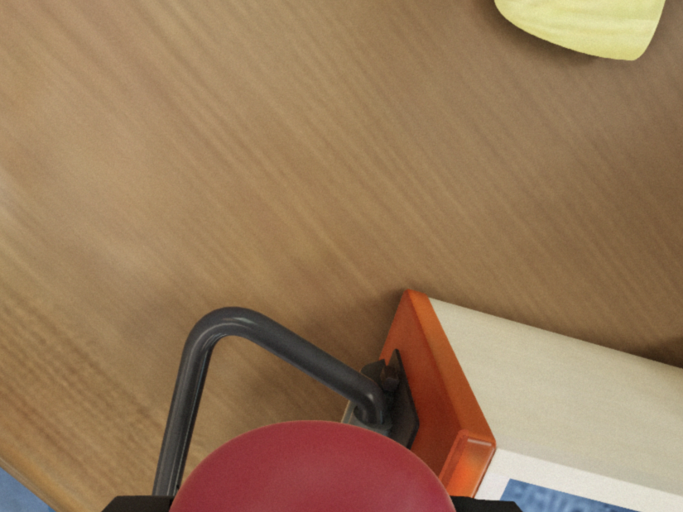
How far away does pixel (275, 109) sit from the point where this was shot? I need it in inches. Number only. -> 7.3
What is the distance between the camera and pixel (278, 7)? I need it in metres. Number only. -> 0.176
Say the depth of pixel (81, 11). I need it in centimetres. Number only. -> 17.5
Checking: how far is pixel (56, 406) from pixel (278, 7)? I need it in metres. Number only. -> 0.159
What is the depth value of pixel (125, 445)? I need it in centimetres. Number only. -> 21.9
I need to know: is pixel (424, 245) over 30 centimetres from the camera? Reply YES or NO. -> NO
